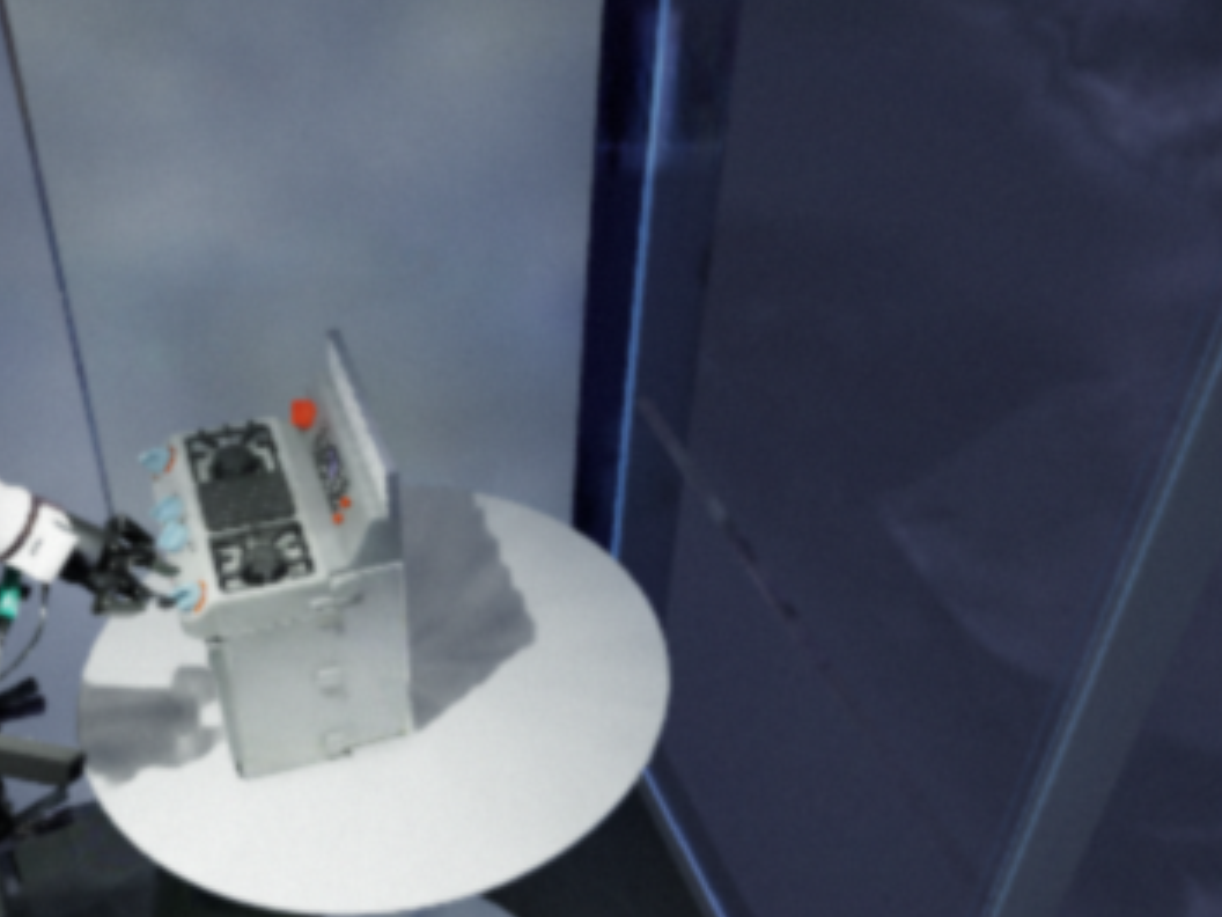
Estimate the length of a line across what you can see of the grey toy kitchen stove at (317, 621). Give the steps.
True span ≈ 51.9 cm
Endpoints: (240, 423), (366, 746)
Apparent span = √((366 − 240)² + (746 − 423)²) = 347 px
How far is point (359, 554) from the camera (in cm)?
182.6
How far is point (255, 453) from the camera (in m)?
2.043
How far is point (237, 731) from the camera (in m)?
1.919
